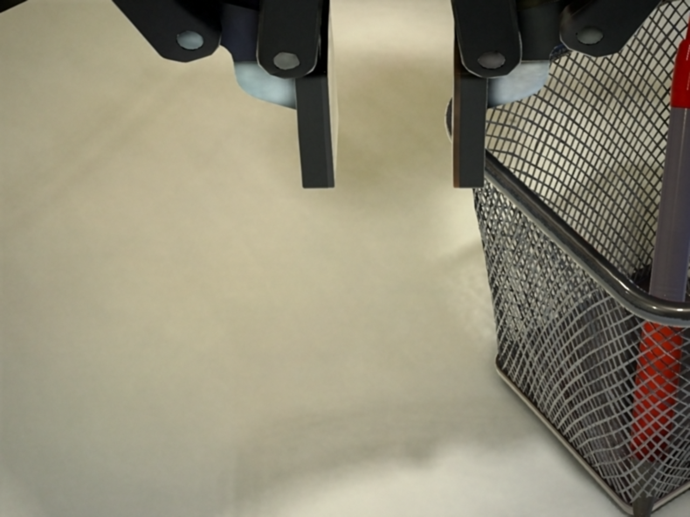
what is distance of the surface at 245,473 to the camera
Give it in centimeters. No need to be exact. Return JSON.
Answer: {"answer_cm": 55}
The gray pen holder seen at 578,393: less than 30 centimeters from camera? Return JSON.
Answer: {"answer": false}
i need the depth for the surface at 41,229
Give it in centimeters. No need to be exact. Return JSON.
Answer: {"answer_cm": 62}
